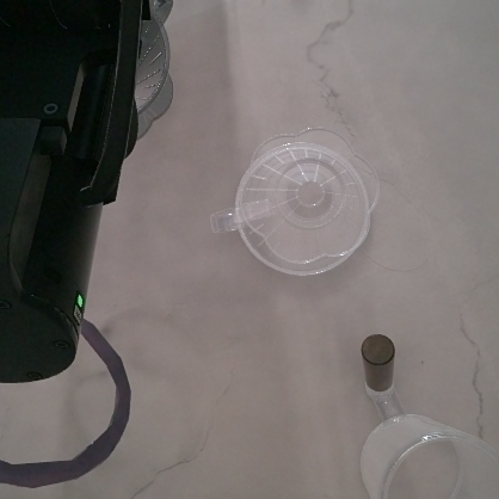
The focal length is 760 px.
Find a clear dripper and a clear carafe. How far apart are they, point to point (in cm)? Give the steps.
Clear dripper: at (284, 236), depth ≈ 53.7 cm
Clear carafe: at (402, 454), depth ≈ 48.0 cm
Gap across the image ≈ 15.1 cm
Depth gap = 53.7 − 48.0 = 5.7 cm
Distance = √(gap across the image² + depth gap²) = √(15.1² + 5.7²) = 16.1 cm
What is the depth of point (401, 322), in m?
0.598
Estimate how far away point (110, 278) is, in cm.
61.3
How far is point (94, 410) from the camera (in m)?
0.601
